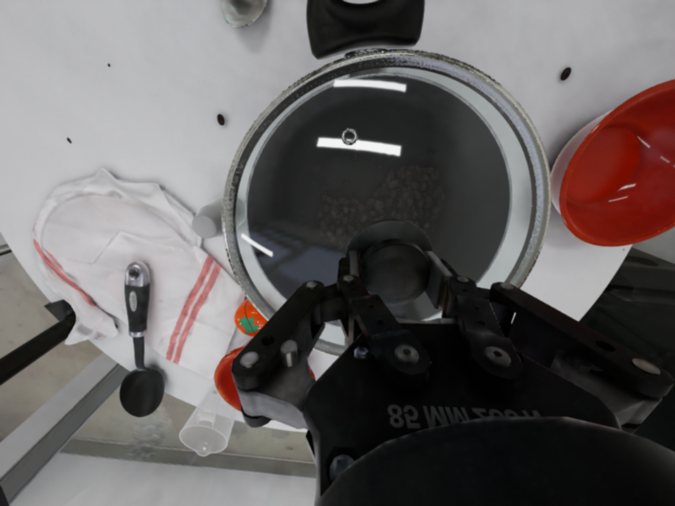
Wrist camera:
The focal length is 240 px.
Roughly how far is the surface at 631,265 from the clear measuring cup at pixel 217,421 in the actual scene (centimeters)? 111.2 centimeters
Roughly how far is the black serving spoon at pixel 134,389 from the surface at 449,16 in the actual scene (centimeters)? 74.5 centimeters
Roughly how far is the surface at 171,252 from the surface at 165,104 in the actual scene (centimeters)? 19.1 centimeters
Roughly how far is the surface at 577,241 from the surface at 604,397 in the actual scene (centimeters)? 37.3 centimeters
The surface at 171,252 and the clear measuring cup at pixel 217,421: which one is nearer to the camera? the surface at 171,252
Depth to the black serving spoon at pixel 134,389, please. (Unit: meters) 0.466 meters
